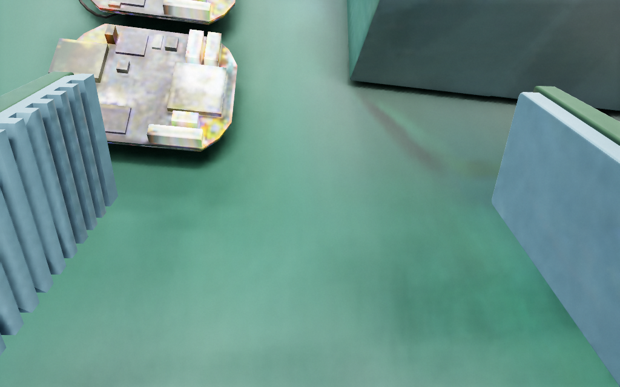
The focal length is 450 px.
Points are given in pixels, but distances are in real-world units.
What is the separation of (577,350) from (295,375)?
98 mm

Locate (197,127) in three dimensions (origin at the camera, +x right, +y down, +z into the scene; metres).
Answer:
(-0.036, -0.022, 0.148)

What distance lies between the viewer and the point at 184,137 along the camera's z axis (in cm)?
14.2

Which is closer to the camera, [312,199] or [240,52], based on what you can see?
[312,199]

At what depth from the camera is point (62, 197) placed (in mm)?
69

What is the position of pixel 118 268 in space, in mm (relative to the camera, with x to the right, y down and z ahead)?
(-60, 24, 142)

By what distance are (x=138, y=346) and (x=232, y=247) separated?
0.041m

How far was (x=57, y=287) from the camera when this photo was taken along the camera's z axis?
137 mm

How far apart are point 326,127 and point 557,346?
0.368 ft

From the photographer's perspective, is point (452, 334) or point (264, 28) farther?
point (264, 28)

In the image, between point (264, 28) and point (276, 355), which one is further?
point (264, 28)

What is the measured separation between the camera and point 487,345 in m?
0.151

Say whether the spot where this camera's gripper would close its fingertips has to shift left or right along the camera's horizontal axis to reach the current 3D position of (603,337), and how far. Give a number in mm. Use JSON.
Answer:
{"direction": "right", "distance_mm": 37}

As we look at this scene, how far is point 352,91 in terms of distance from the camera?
18.7 cm

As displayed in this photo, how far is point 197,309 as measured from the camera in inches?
5.54

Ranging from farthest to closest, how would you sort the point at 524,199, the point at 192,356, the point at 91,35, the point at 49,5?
the point at 49,5, the point at 91,35, the point at 192,356, the point at 524,199

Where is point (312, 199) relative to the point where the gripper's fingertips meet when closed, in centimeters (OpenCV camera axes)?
(0.2, 1.1, 7.9)

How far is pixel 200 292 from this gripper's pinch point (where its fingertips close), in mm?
79

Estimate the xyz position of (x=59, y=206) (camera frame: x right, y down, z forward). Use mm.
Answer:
(-37, 2, 68)

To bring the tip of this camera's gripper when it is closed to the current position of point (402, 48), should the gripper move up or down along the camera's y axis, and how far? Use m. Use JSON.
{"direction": "up", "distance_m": 0.045}

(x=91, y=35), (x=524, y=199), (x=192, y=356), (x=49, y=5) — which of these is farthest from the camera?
(x=49, y=5)

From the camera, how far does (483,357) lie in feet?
0.489

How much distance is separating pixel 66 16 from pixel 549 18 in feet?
0.590

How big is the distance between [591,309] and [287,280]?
0.333 feet

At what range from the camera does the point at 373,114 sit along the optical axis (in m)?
0.184

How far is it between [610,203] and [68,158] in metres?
0.075

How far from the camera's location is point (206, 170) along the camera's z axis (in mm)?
161
